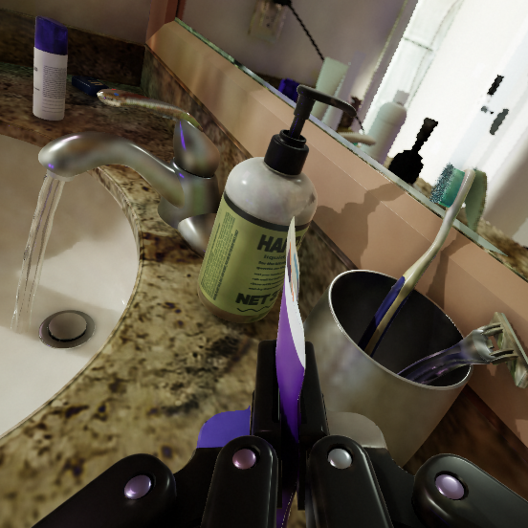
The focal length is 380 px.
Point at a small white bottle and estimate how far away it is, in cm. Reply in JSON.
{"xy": [53, 66], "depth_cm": 45.9}
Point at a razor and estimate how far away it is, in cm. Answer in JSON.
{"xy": [473, 352], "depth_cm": 17.8}
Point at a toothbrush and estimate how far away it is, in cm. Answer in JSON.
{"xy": [375, 331], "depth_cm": 21.5}
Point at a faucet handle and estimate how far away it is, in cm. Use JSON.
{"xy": [188, 145], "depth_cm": 35.0}
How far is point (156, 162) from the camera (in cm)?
35.0
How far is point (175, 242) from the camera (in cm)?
36.5
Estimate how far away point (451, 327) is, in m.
0.21
